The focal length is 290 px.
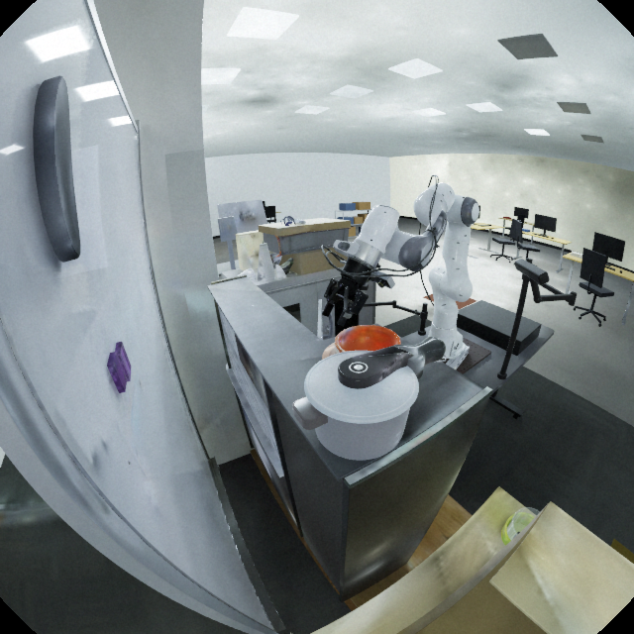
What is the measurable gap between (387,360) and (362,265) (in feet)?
1.462

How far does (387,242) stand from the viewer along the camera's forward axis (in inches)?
29.56

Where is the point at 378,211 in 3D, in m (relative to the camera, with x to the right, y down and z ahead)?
(0.163, -0.278, 0.723)

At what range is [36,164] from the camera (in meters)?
0.136

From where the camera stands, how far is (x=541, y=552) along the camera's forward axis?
0.252m

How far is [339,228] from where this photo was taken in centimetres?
165.5

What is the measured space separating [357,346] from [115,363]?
404mm

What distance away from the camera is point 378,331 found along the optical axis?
0.528 meters

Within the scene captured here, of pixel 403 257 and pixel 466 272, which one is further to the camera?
pixel 466 272

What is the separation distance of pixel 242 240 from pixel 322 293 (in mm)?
598

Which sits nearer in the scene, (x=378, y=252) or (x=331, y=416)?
(x=331, y=416)

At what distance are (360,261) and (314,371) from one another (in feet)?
1.477

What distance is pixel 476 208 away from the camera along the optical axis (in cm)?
89.5

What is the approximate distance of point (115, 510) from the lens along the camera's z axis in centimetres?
17.6

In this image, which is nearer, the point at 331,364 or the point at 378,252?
the point at 331,364

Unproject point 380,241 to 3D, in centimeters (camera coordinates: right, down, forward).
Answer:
(16.7, -19.8, 73.1)

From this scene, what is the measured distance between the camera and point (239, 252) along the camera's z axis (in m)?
1.785
